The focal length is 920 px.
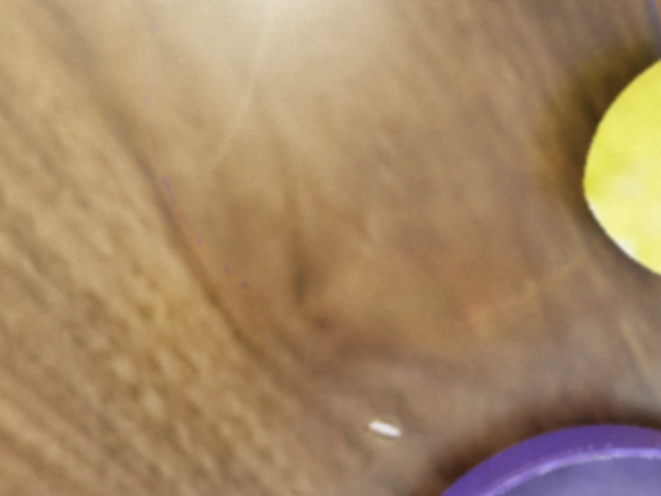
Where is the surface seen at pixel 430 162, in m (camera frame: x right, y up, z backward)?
(0.020, 0.017, -0.177)

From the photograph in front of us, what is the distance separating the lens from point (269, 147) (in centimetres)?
17.7

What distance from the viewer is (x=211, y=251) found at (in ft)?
0.593

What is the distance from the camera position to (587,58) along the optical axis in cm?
17.3

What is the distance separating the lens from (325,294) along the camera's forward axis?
18.3 centimetres

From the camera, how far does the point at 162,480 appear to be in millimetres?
190

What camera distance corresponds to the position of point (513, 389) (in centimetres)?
18.7

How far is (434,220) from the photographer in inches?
7.07

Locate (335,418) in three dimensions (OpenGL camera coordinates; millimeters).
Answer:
(2, -33, -188)

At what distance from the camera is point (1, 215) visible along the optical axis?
179 mm

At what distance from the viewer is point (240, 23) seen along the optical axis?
17.2cm

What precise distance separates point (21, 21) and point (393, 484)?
0.113m

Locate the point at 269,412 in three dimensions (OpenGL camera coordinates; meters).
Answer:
(-0.011, -0.032, -0.187)
